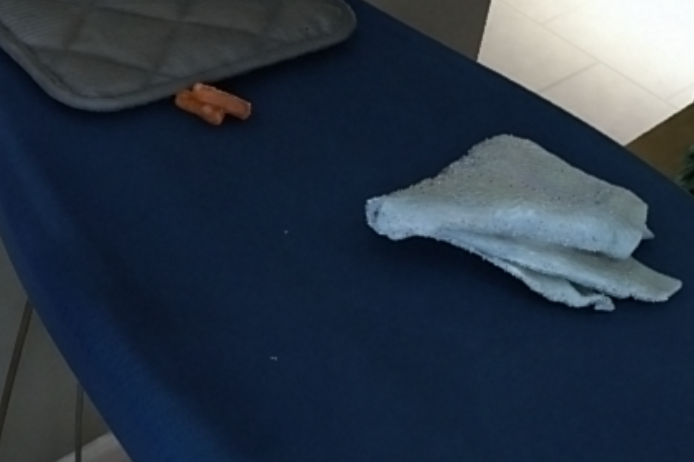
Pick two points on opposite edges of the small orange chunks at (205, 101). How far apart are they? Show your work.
Actual size ~ 3.9 cm
Edges: (180, 91), (245, 118)
Size in pixels = sqrt((245 - 180)**2 + (118 - 91)**2) = 70 px
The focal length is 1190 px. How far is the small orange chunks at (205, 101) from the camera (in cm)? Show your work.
Depth = focal length * actual size / size in pixels = 1190 * 3.9 / 70 = 66.3 cm
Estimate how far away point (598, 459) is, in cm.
51.6
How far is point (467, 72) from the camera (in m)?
0.72
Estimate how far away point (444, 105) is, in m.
0.69
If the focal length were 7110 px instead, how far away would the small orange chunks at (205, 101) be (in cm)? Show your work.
Depth = focal length * actual size / size in pixels = 7110 * 3.9 / 70 = 396.1 cm
